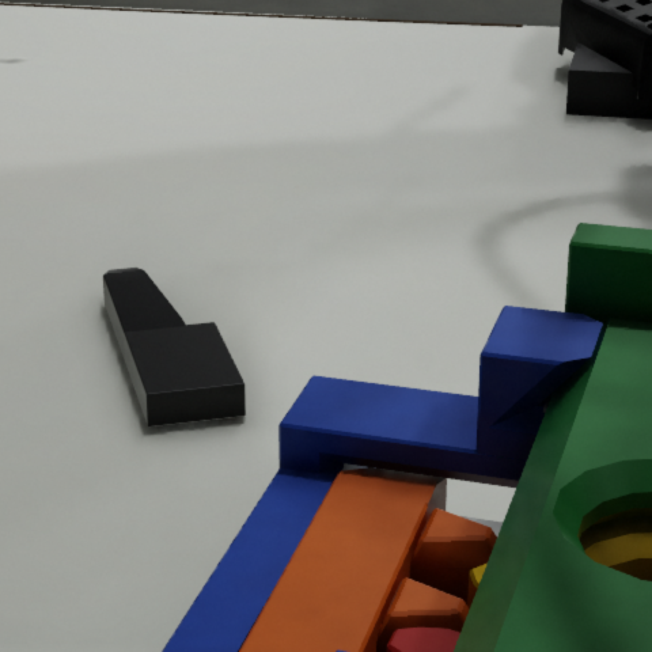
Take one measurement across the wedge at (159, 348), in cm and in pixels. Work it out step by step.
True size ≈ 1.7 cm
Edge pixels: (125, 361), (217, 328)
Apparent size = sqrt((217 - 125)^2 + (361 - 328)^2) = 98 px
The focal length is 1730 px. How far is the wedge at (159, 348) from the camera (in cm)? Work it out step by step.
Distance from the camera = focal length * true size / apparent size = 1730 * 1.7 / 98 = 30.0 cm
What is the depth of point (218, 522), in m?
0.248
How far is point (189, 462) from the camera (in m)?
0.265
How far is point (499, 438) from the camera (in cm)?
16.5
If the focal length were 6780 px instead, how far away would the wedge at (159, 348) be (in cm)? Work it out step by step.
Distance from the camera = focal length * true size / apparent size = 6780 * 1.7 / 98 = 117.6 cm
